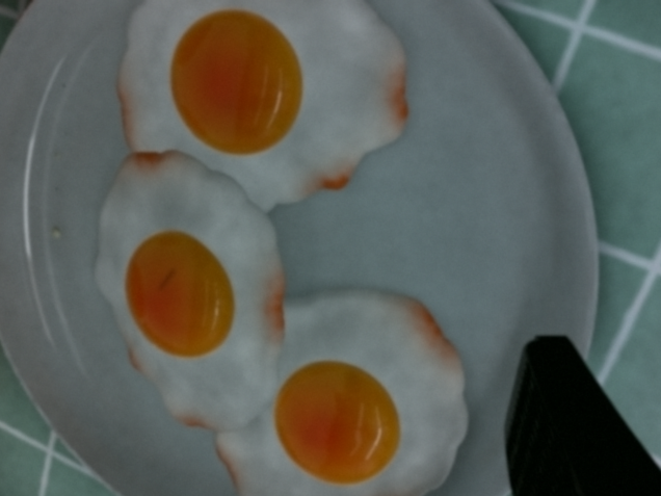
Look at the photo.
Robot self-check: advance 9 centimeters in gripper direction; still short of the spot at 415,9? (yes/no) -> Yes
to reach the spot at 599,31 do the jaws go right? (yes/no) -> Yes
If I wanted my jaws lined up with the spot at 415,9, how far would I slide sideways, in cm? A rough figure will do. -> Right: 4 centimeters
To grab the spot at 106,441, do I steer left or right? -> Left
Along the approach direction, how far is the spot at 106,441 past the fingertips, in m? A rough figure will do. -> Approx. 0.09 meters
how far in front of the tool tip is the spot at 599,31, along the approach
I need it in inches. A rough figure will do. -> Approx. 4 inches
